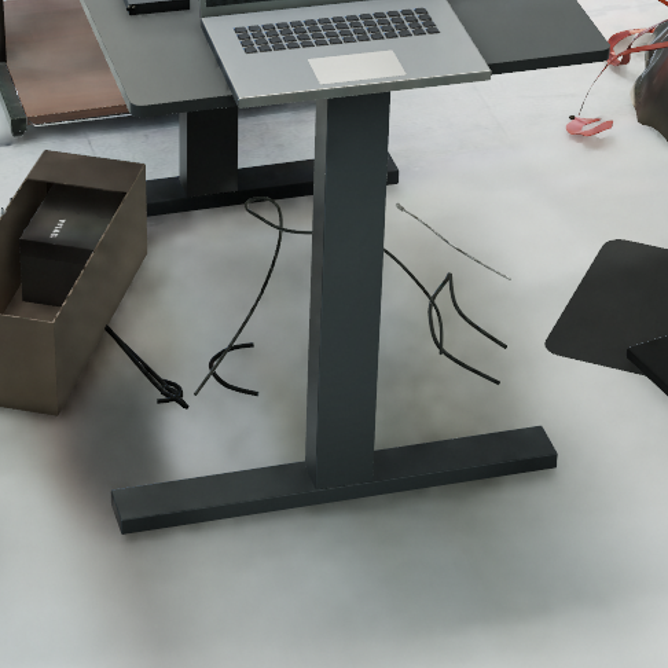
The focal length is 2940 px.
### Work out how far the carton at (x=30, y=358) is from the camera's viewpoint.
4.10 m

### Distance between the carton at (x=30, y=358) and the spot at (x=320, y=188) please
0.60 m

### What is the distance between the camera and the spot at (x=0, y=333)?
4.09 m

### Could you tell me how far apart the spot at (x=99, y=68) and the spot at (x=0, y=333) really are?
0.91 m

### Estimate how far from the lens the spot at (x=476, y=468) is.
4.02 m

### Distance of the spot at (x=296, y=506) from the lens?
3.97 m

### From the camera's viewpoint, is the spot at (x=320, y=188) closer in than the spot at (x=99, y=68)? Reply YES or NO.
YES

